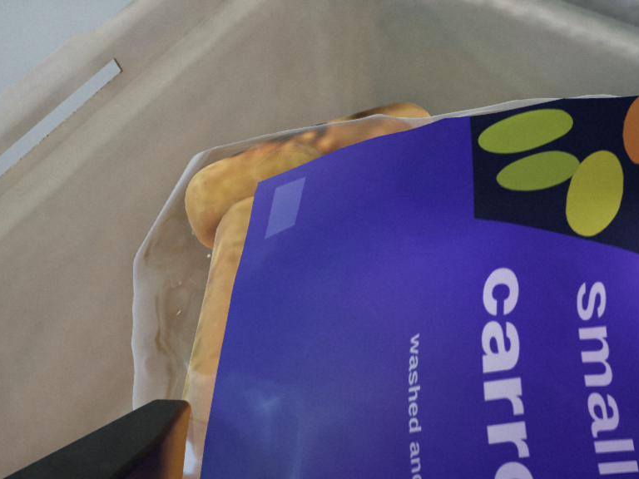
(1) Report the depth value at pixel x=527, y=350.
Solution: 3.5 in
(2) Is pixel x=410, y=313 farther from the camera than pixel x=299, y=78?
Solution: no
(3) need distance pixel x=299, y=78 to pixel x=527, y=350
Solution: 4.5 in
(4) Work out how far pixel x=519, y=265 is from the camera's viewpoint.
Solution: 3.9 in
(5) I want the one farther from the camera, pixel x=347, y=180 or pixel x=27, y=313.
Solution: pixel x=27, y=313
(6) Estimate how far from the lens pixel x=72, y=395 is.
Solution: 6.5 in
